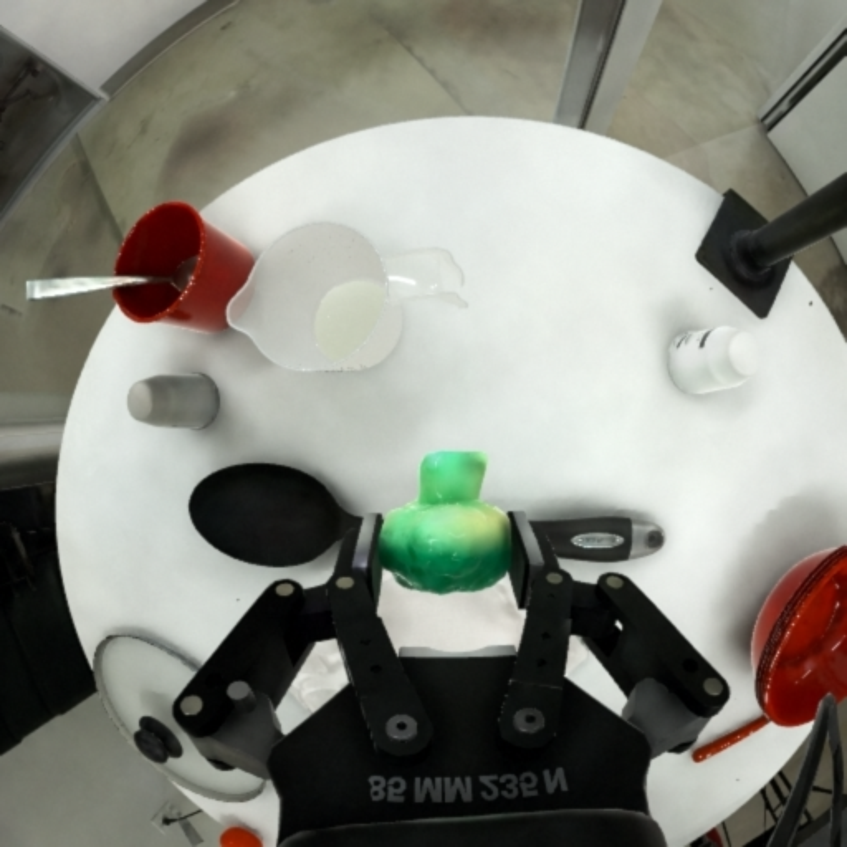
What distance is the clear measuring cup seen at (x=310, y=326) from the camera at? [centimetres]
~29.3 centimetres
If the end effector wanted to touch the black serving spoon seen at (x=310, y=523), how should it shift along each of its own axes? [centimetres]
left: 9.1 centimetres, then down: 7.2 centimetres, then forward: 10.9 centimetres
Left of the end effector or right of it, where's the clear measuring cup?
left
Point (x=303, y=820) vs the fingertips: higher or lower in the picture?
lower
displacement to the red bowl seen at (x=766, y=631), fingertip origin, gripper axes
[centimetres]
right: 24.9 centimetres, then down: 12.3 centimetres, then forward: 0.6 centimetres
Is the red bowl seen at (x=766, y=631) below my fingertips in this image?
yes
